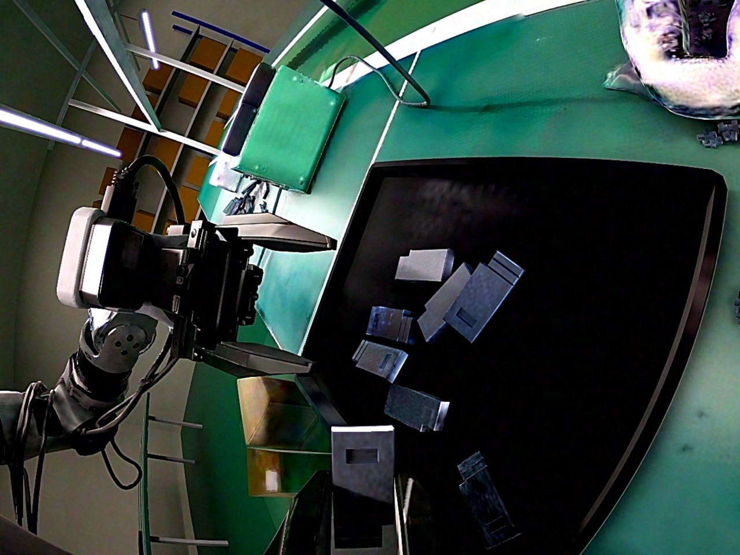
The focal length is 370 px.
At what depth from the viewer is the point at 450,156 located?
0.23 metres

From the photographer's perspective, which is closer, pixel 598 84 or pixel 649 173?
pixel 649 173

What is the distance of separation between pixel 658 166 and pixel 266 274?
18.24 inches

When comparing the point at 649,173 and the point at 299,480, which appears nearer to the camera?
the point at 649,173

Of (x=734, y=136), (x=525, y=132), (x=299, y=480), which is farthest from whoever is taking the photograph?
(x=299, y=480)

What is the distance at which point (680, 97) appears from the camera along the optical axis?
8.4cm

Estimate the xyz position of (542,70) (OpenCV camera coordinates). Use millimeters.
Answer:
(101, -121, 175)

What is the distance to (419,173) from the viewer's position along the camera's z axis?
0.24 m

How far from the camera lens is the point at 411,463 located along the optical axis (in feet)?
0.58

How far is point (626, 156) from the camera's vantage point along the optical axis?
0.12 m

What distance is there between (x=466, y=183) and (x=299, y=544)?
0.19 meters

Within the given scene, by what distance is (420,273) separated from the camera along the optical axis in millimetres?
206

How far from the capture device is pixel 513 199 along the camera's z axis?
0.17m

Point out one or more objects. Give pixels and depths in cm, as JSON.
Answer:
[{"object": "green power box", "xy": [271, 150], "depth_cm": 39.3}, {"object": "rectangular block", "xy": [363, 510], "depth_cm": 9.7}, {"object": "cord", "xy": [376, 45], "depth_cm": 16.2}]

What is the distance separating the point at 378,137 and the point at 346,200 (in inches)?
2.66

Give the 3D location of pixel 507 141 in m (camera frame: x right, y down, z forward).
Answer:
(0.078, -0.077, 0.188)

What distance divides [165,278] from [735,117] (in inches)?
10.36

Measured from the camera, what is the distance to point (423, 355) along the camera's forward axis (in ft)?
0.64
